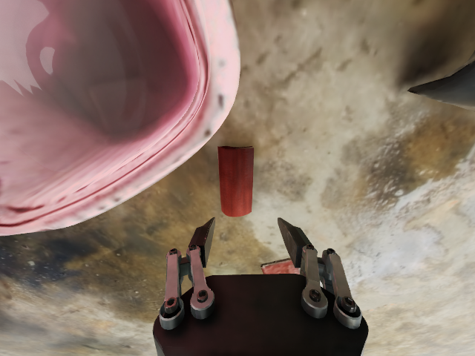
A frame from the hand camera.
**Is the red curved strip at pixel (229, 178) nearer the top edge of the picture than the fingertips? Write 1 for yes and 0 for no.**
1.

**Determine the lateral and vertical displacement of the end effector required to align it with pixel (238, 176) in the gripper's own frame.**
Move 0.9 centimetres left and 4.3 centimetres up.

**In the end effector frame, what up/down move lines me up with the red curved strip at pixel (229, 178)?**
4.1 centimetres up relative to the gripper axis.

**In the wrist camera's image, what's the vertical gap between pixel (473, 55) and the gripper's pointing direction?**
About 17.2 centimetres up.

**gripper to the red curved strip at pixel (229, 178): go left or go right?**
The red curved strip at pixel (229, 178)? left.

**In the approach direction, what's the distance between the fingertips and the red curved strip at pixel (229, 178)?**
Around 2.8 centimetres forward.

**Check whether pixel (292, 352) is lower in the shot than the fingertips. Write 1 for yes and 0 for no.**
1.

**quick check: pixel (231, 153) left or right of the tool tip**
Left, as far as I can tell.

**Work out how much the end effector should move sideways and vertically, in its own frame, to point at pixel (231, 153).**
You'd move 1.8 centimetres left and 7.2 centimetres up.

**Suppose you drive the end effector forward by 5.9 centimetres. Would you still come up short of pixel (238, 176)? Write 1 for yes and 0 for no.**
0

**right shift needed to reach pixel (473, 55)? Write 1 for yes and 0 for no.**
1

